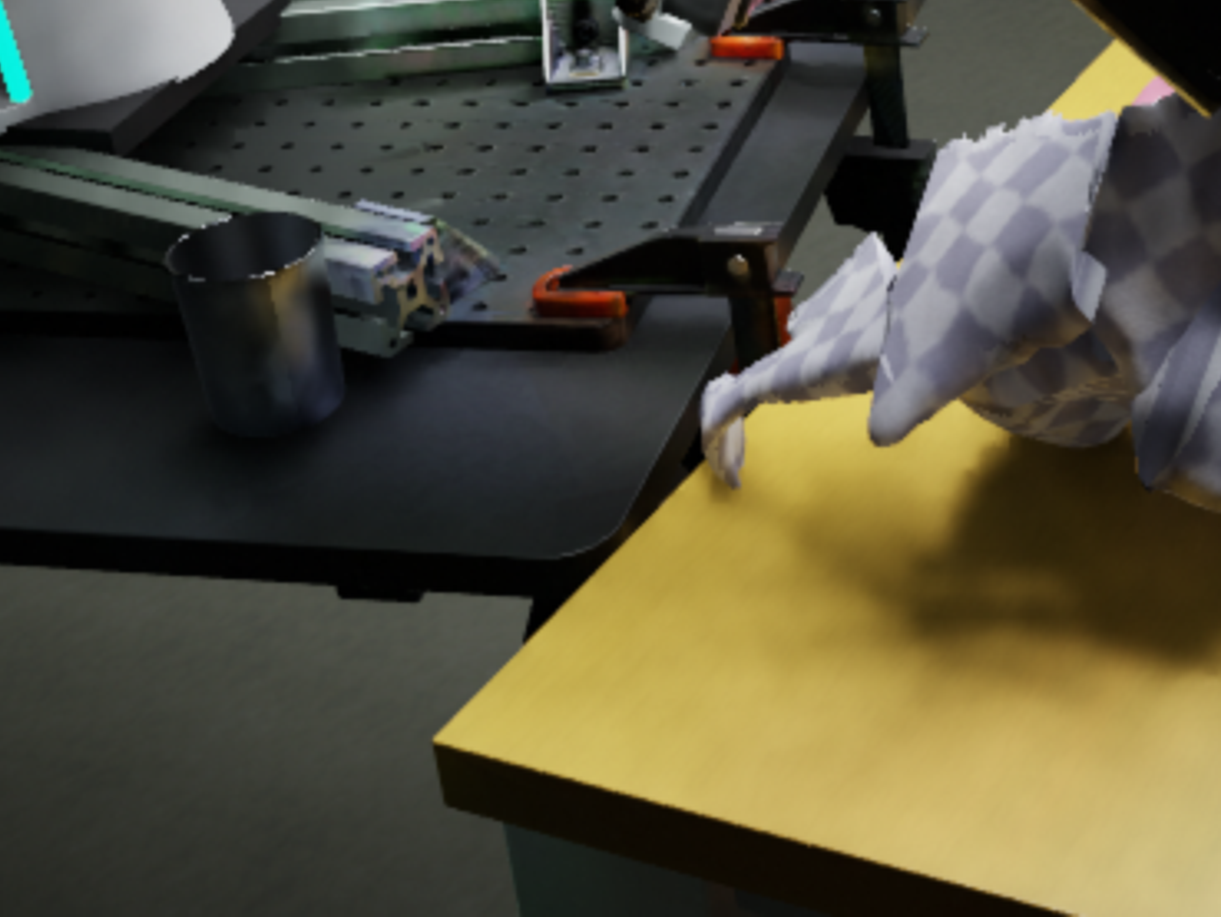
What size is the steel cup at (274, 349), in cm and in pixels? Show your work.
Physical size ≈ 8.9 cm
Edges: (233, 215), (299, 430)
Size in the image = √((299 − 233)² + (430 − 215)²) = 225 px
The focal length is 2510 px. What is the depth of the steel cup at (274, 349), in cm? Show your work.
Depth = focal length × physical size / size in the image = 2510 × 8.9 / 225 = 99.3 cm
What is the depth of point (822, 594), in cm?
84.1
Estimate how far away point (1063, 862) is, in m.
0.712
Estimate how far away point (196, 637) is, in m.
2.146
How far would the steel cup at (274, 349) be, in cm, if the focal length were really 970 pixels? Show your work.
Depth = focal length × physical size / size in the image = 970 × 8.9 / 225 = 38.4 cm
